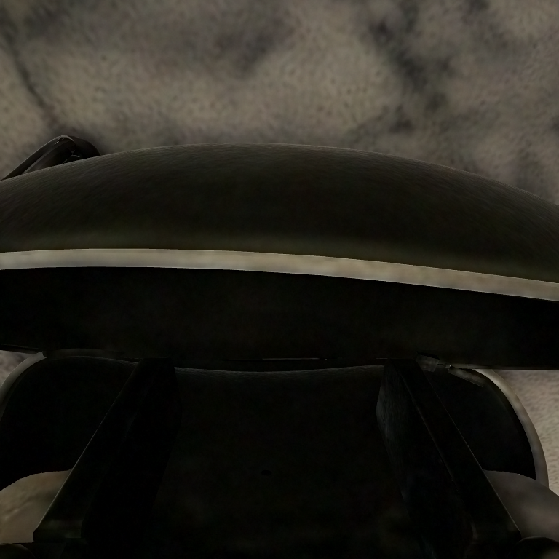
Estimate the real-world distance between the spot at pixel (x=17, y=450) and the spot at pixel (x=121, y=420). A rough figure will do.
Approx. 7cm.
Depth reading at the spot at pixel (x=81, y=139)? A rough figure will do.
Approx. 8cm.
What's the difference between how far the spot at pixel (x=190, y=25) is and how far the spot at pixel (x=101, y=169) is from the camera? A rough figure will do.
Approx. 3cm.
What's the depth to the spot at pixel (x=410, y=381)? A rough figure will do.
Approx. 7cm.
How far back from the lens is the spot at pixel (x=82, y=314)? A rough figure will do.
Approx. 10cm.
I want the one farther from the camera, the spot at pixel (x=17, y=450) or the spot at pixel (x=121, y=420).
The spot at pixel (x=17, y=450).
